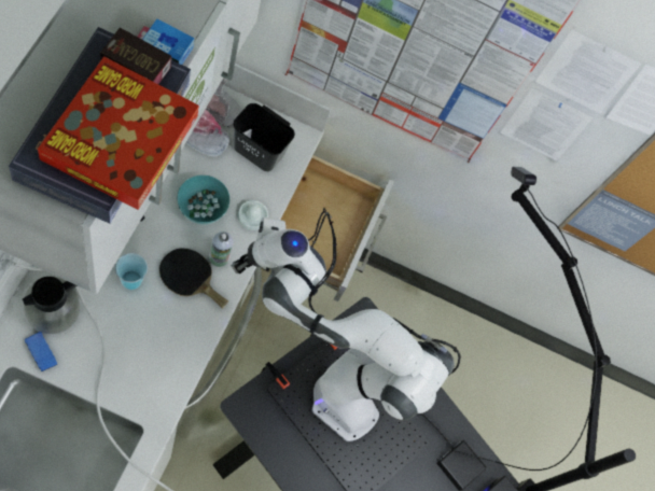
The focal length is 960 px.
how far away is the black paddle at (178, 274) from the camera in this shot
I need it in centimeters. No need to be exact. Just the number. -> 308
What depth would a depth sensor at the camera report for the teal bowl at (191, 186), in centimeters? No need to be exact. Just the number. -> 319
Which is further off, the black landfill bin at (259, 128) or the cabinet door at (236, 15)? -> black landfill bin
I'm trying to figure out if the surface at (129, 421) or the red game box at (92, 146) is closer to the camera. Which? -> red game box at (92, 146)
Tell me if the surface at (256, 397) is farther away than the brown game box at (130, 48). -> Yes
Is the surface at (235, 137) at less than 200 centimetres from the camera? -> No
